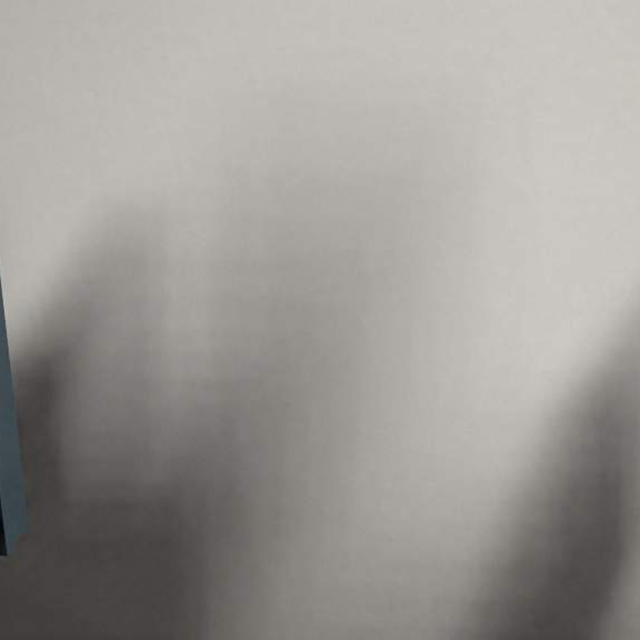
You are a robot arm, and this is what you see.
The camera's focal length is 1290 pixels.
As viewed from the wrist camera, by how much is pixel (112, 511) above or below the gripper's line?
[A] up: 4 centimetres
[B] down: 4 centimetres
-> B
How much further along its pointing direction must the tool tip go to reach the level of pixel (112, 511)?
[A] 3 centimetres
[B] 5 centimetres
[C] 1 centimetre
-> B
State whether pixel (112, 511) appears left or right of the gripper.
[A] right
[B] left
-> B
